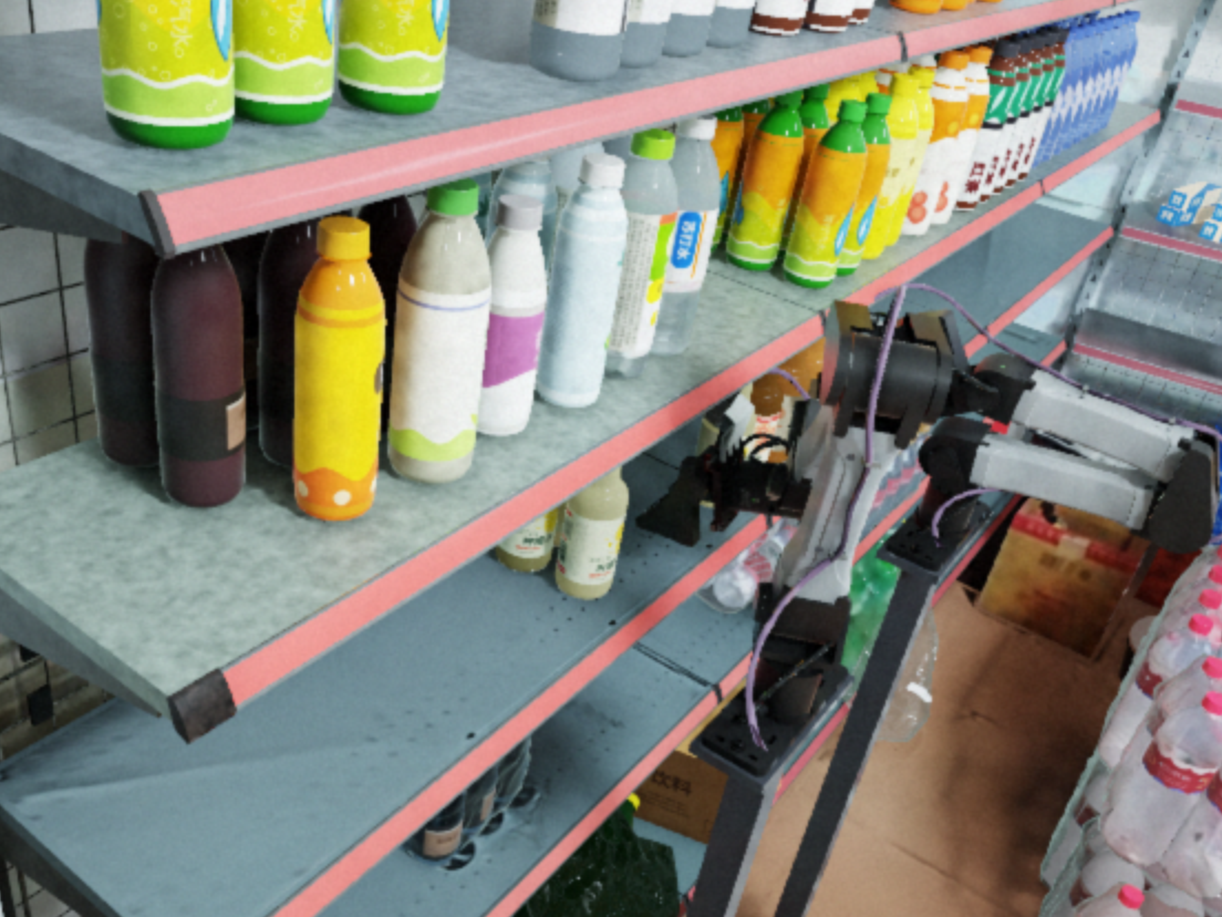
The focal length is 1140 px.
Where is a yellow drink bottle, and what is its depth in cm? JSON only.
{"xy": [344, 490], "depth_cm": 82.8}
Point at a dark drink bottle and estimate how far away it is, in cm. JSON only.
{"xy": [206, 324], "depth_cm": 75.7}
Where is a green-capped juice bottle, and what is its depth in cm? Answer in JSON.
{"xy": [756, 215], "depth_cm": 135.9}
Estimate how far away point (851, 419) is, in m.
0.929
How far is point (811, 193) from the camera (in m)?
1.319
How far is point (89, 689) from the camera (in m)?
1.132
